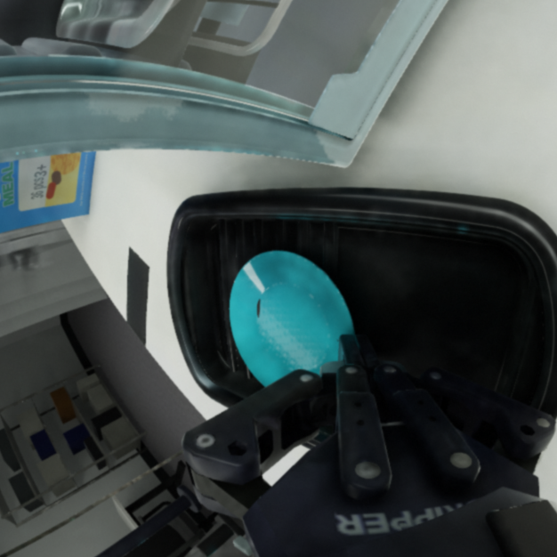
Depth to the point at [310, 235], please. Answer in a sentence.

The camera sees the point at [310, 235] at a depth of 18.0 cm.

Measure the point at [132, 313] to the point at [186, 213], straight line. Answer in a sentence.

Measured point to point, the point at [132, 313] and the point at [186, 213] are 21.6 cm apart.

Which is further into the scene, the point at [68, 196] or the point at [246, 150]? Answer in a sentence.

Of the point at [68, 196] and the point at [246, 150], the more distant from the viewpoint is the point at [68, 196].

